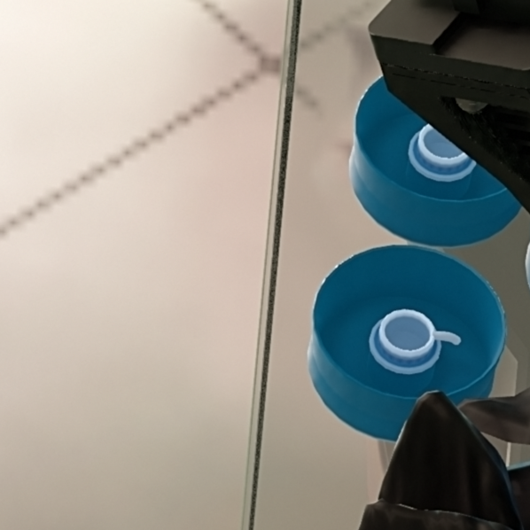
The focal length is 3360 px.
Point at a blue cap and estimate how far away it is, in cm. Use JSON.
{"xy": [413, 331], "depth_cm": 99.2}
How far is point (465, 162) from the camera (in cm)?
102.6
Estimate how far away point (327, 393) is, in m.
0.981
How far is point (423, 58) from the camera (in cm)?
75.9
